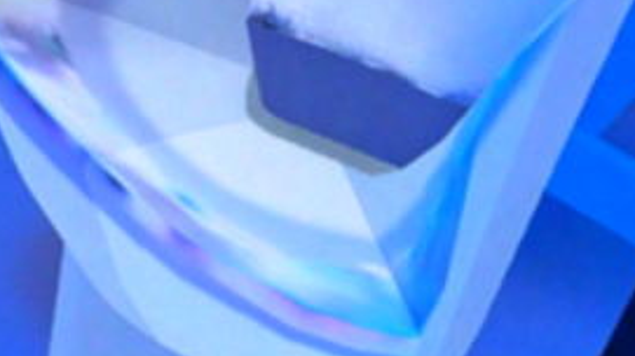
**Question:** Ranking pixel (373, 160) and pixel (291, 204) by distance from the camera, which comes out farther?
**Answer:** pixel (373, 160)

**Question:** Find the depth of pixel (167, 268). (Unit: cm) Leave out the unit.
**Answer:** 75.5

**Question:** What's the camera depth reading for pixel (151, 268)? (Unit: cm) Leave out the unit.
**Answer:** 78.1

**Question:** How far does the camera sit from pixel (186, 137)? (Unit: cm) Leave out the unit.
**Answer:** 85.6

**Question:** Range to pixel (420, 207)? (Unit: cm) Leave out the unit.
**Answer:** 81.3

**Question:** I'd like the distance from the camera to pixel (97, 76). (Unit: cm) Leave out the unit.
**Answer:** 84.7

